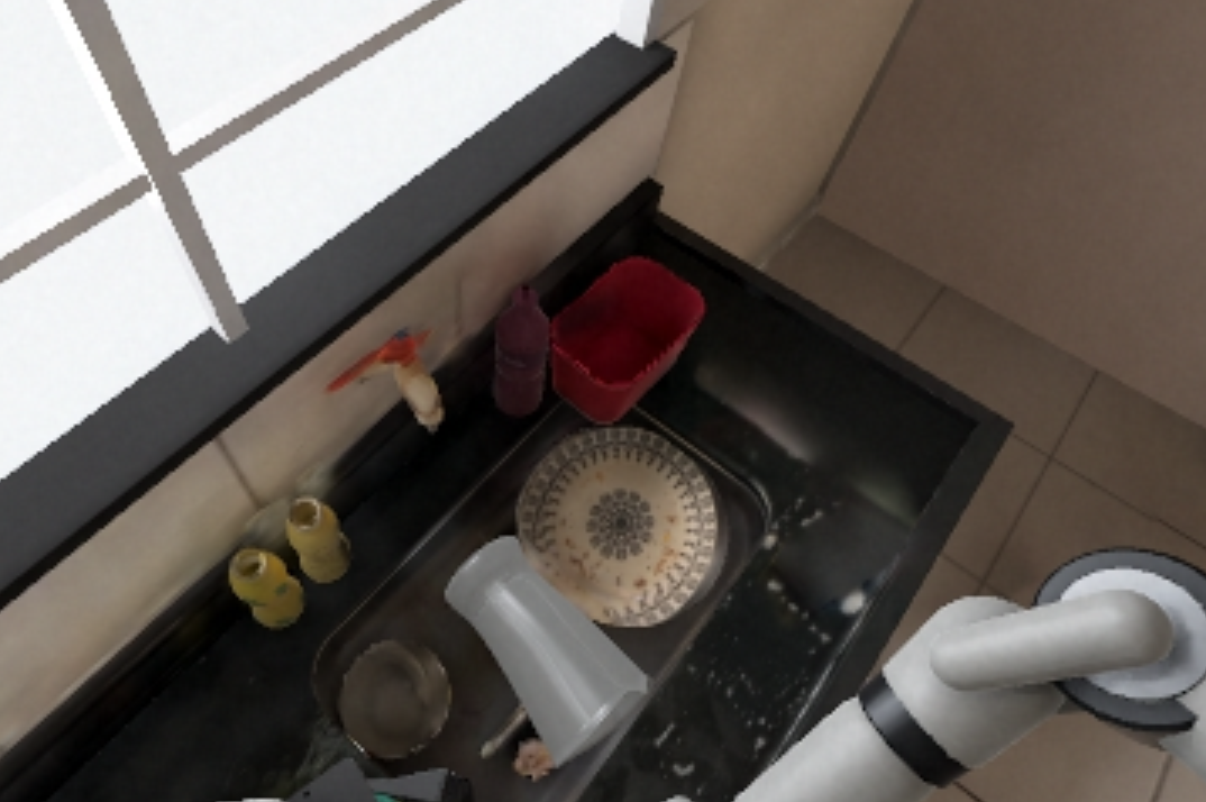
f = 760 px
Depth comparison of the yellow leaf print bottle near x=254, y=581 and the purple bottle near x=520, y=345: the farther is the purple bottle.
The patterned dirty plate near x=608, y=503 is approximately 26.8 cm in width.
The real width of the round dish near x=399, y=716 is roughly 13.3 cm.
Measured across, the red container near x=641, y=345 comes to 15.1 cm.
The direct distance between the pale yellow bottle near x=321, y=547 and the tapered container near x=550, y=668 works out to 28.4 cm.
Straight-line distance, the yellow leaf print bottle near x=254, y=581 to the purple bottle near x=520, y=345: 36.9 cm.
